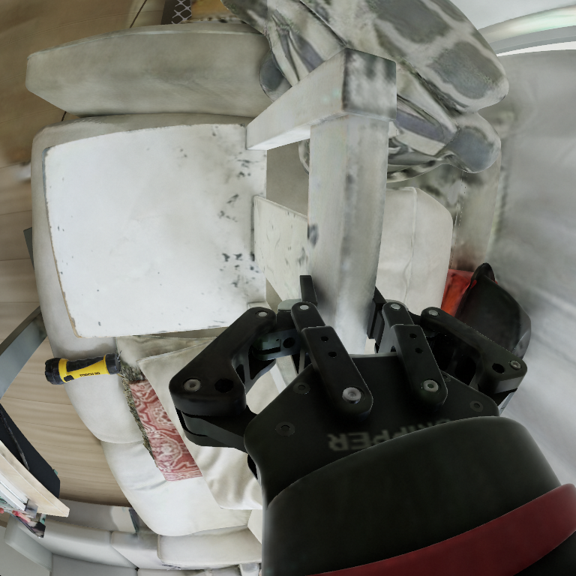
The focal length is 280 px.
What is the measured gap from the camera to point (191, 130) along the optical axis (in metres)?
0.28

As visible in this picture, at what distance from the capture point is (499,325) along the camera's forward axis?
327mm

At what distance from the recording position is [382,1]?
0.20 m

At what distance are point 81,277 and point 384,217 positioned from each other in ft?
1.33

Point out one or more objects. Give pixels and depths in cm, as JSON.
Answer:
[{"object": "white small chair", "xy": [155, 193], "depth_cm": 29.8}]

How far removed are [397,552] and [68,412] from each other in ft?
5.49

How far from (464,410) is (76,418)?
1.68 metres

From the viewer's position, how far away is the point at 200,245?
338mm

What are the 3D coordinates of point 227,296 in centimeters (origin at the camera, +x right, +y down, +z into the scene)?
(-8.1, 1.2, 37.4)

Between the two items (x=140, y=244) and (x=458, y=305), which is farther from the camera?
(x=458, y=305)

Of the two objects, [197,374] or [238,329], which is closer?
[197,374]

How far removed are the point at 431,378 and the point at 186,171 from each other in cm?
32.0

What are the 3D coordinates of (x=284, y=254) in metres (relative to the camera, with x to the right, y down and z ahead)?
(-0.003, -0.028, 0.238)

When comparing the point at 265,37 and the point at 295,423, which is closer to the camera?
the point at 295,423

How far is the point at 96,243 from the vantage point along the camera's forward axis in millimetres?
296

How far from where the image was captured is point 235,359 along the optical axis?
0.10 m

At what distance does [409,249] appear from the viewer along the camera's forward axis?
33.5 cm

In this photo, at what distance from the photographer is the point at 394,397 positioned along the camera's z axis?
8.0 centimetres
